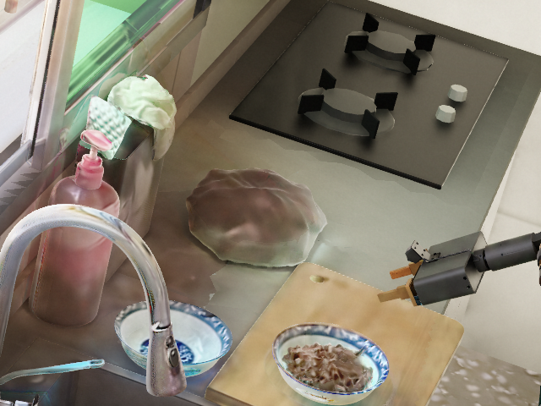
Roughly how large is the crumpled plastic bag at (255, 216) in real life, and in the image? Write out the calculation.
True size ~ 24.4 cm
Opposite edges: (186, 206), (324, 226)
Size in the image = sqrt((324 - 186)**2 + (226 - 206)**2) = 139 px
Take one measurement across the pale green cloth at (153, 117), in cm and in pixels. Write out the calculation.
True size ~ 13.0 cm
Opposite edges: (124, 78), (172, 141)
Size in the image = sqrt((172 - 124)**2 + (141 - 78)**2) = 79 px
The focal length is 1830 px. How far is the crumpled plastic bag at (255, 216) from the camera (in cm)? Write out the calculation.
Depth = focal length * true size / size in the image = 1830 * 24.4 / 139 = 321.2 cm
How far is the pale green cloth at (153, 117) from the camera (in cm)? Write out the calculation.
Depth = focal length * true size / size in the image = 1830 * 13.0 / 79 = 301.1 cm
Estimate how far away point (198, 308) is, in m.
2.787
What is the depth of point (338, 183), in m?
3.377
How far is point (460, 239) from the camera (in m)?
2.888
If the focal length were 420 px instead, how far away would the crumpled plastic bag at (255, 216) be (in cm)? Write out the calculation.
Depth = focal length * true size / size in the image = 420 * 24.4 / 139 = 73.7 cm
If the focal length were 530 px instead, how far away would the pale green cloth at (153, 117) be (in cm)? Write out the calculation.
Depth = focal length * true size / size in the image = 530 * 13.0 / 79 = 87.2 cm
